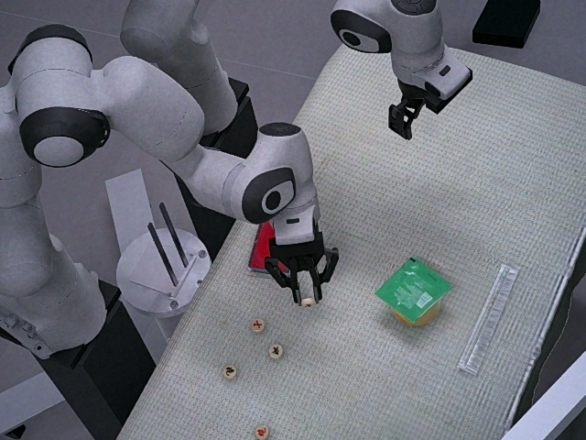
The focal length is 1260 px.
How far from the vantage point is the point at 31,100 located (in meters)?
1.712

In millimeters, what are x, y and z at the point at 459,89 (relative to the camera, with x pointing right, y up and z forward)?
(272, 214, 2059)

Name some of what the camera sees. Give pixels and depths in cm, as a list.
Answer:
- green sachet packet (414, 282): 219.1 cm
- clear plastic strip (484, 327): 218.8 cm

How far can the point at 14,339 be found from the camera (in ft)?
7.489

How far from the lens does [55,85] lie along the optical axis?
5.623ft

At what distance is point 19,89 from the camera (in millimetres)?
1743

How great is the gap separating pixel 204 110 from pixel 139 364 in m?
0.519

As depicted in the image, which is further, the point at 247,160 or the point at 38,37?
the point at 247,160

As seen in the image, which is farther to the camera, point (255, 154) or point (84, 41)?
point (255, 154)

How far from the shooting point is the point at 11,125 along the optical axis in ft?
5.793

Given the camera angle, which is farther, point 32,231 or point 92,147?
point 32,231

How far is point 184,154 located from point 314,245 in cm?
32.8

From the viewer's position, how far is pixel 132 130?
1.782 m

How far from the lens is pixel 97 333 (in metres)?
2.271

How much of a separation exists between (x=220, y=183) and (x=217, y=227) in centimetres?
77.7

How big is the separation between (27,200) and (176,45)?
0.438 m

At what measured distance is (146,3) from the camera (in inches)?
84.46

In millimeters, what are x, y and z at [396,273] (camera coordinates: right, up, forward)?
(183, -94, 2208)
